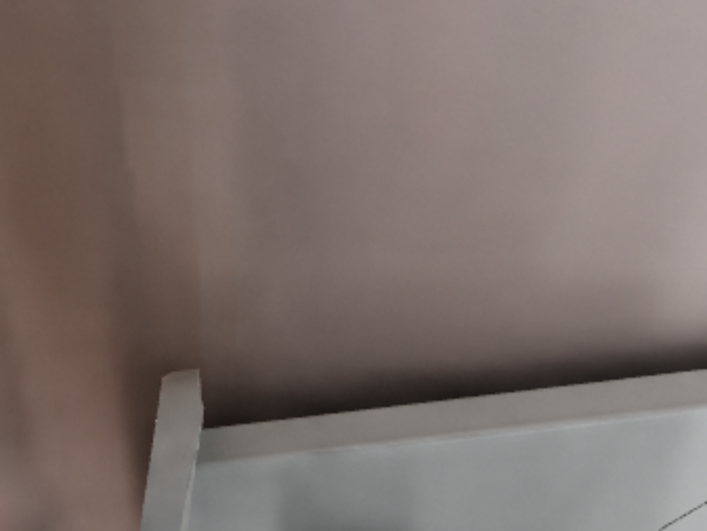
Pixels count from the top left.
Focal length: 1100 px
In this image, the depth of the spot at (183, 1) is roughly 75 mm.
The photo places the spot at (598, 296) at a depth of 86 mm.
The spot at (263, 164) is at a depth of 81 mm.
Measured from the camera, the spot at (422, 469) is 82 mm away.
The camera is separated from the spot at (668, 343) by 88 mm.
The spot at (343, 429) has a depth from the camera of 83 mm.
